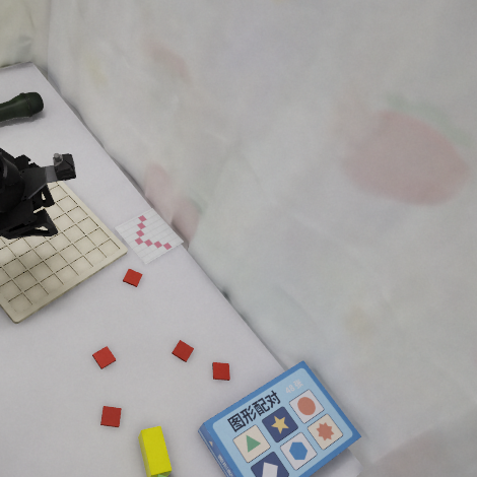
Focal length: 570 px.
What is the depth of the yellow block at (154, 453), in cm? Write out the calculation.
True size ≈ 5.8 cm
Edges: (148, 428), (159, 473)
Size in the image = √((159 − 148)² + (473 − 428)²) = 46 px
Depth = focal length × true size / size in the image = 570 × 5.8 / 46 = 71.9 cm
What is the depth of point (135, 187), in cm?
112.9
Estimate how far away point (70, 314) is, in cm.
88.8
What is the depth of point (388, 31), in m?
0.590
